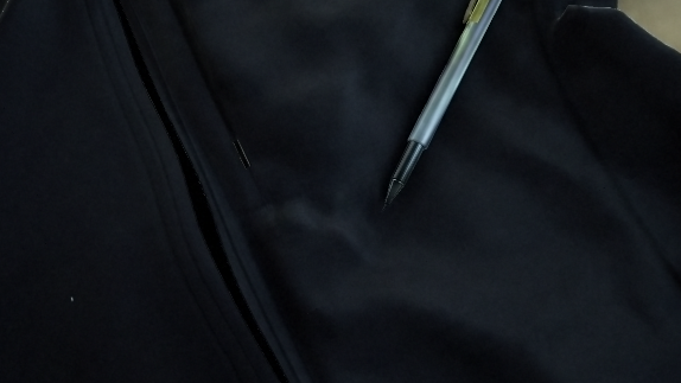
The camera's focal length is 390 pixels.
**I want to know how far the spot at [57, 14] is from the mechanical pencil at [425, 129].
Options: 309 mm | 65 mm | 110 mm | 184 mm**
184 mm

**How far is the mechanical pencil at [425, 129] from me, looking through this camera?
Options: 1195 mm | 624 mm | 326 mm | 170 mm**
170 mm

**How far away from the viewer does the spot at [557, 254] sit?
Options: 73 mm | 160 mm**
160 mm

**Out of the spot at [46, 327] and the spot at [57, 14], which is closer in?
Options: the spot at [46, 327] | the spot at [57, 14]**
the spot at [46, 327]

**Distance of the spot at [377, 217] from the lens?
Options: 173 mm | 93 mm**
173 mm

